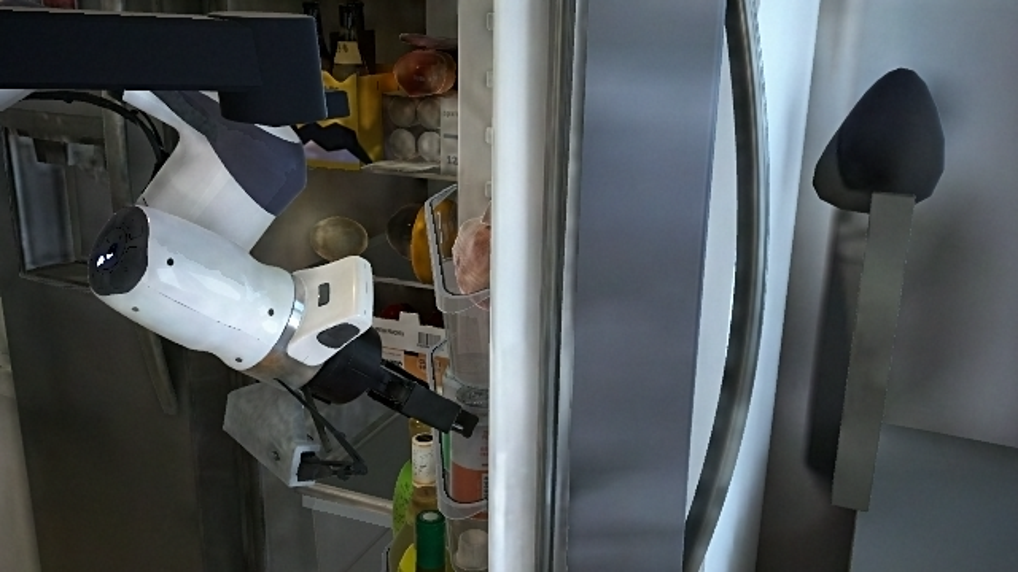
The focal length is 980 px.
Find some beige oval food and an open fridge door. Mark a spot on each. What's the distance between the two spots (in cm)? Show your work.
Beige oval food: pixel (352, 235), depth ≈ 155.9 cm
Open fridge door: pixel (635, 143), depth ≈ 69.6 cm
Offset in the image plane ≈ 33.9 cm
Depth offset = 155.9 - 69.6 = 86.3 cm
Total distance = sqrt(offset in the image plane^2 + depth offset^2) = sqrt(33.9^2 + 86.3^2) = 92.7 cm
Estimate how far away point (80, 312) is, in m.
1.460
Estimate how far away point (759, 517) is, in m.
1.850
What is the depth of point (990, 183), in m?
1.556
